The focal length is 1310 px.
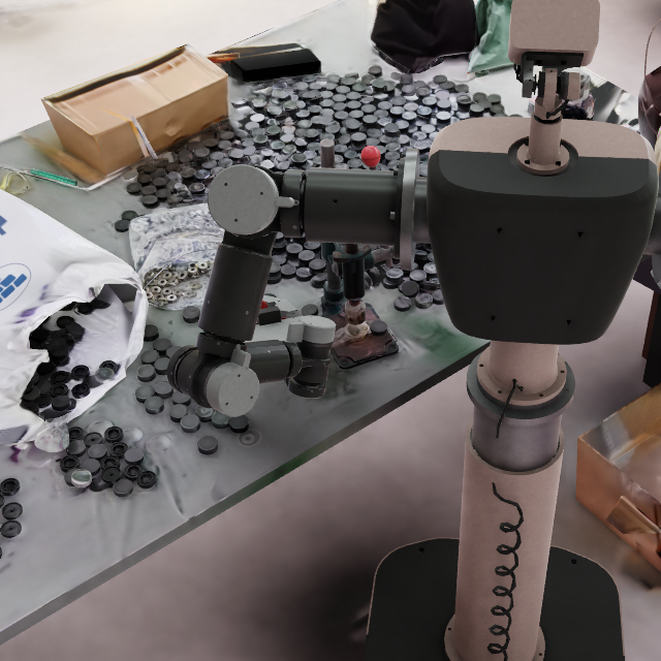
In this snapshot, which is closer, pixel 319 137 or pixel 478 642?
pixel 478 642

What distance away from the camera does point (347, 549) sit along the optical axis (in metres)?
2.968

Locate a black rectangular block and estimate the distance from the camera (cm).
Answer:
(266,66), 309.8 cm

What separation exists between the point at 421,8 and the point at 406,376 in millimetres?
1128

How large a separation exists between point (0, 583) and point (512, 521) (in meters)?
0.829

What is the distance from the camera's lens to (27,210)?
2.623 m

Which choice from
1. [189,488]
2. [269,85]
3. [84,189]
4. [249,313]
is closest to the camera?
[249,313]

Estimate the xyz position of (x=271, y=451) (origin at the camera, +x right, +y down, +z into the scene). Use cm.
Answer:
(-10.3, 21.1, 227.5)

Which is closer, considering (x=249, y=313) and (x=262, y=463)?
(x=249, y=313)

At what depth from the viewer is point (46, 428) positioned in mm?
2297

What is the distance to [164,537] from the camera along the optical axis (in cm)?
215.7

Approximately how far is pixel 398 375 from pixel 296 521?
75.5 cm

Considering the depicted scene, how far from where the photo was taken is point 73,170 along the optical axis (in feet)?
9.476

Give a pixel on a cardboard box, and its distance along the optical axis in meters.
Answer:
(168, 116), 2.863 meters

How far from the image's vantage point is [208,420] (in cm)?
232.9

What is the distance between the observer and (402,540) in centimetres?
298.2

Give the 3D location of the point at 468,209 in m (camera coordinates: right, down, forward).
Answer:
(0.176, -0.155, 1.668)

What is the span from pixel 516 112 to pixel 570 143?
130.6 cm

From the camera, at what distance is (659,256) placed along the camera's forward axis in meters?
1.754
